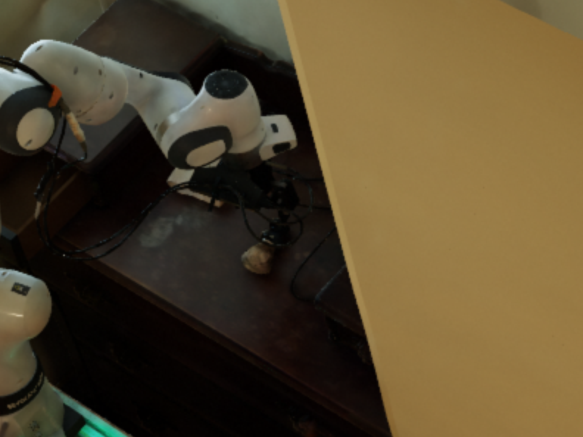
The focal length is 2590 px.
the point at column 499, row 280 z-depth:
325 cm
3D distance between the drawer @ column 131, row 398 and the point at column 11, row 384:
93 cm
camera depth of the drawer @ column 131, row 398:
514 cm
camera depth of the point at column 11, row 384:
422 cm
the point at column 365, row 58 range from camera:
308 cm
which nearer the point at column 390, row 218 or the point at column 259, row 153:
The point at column 390, row 218
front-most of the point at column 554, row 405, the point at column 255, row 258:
The point at column 554, row 405
